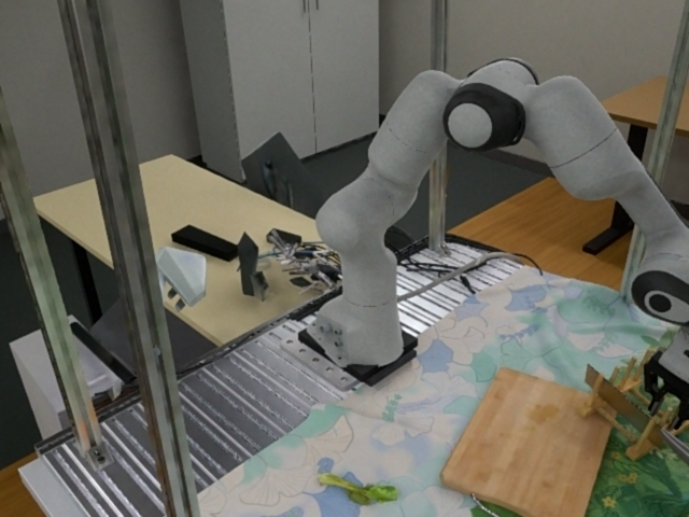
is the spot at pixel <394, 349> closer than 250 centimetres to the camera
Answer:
Yep
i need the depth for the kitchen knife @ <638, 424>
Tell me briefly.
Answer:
Around 122 centimetres.
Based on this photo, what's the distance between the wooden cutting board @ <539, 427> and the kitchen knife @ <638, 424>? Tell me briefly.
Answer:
About 17 centimetres apart.
